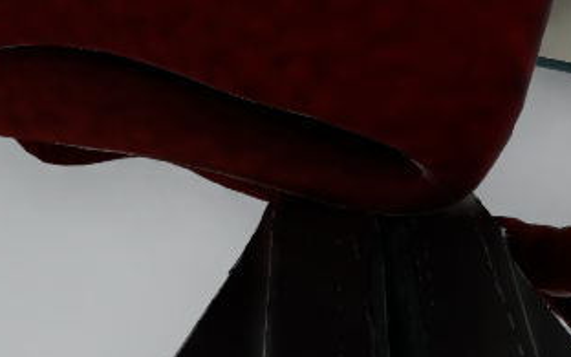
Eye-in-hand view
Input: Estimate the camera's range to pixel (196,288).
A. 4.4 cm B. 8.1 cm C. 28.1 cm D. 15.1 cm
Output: D
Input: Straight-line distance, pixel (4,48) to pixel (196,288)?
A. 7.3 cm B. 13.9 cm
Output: A
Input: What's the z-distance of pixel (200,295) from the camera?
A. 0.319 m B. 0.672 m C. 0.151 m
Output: C
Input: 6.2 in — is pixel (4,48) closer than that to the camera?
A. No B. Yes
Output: B
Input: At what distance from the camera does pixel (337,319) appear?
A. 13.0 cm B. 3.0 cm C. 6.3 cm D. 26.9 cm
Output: C
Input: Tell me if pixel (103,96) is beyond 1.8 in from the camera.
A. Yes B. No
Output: A
